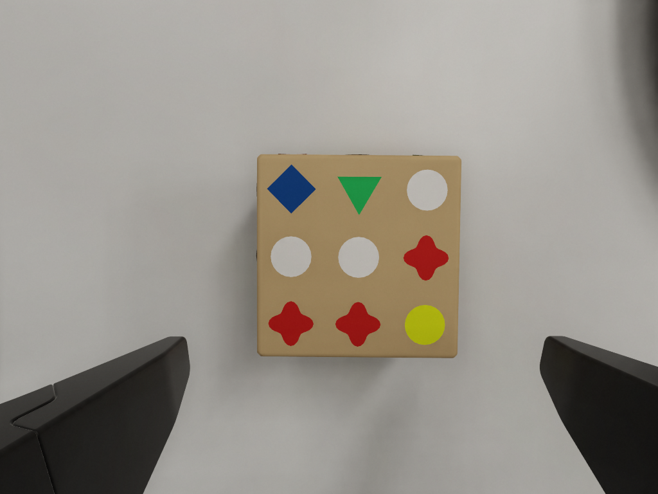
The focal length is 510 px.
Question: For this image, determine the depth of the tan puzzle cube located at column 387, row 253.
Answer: approx. 0.138 metres

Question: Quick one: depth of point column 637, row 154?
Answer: approx. 0.192 metres

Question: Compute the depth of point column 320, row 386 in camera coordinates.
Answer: approx. 0.196 metres

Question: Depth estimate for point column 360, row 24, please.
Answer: approx. 0.189 metres

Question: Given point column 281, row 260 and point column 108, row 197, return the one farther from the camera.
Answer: point column 108, row 197

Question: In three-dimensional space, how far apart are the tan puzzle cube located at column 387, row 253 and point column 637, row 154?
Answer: approx. 0.120 metres

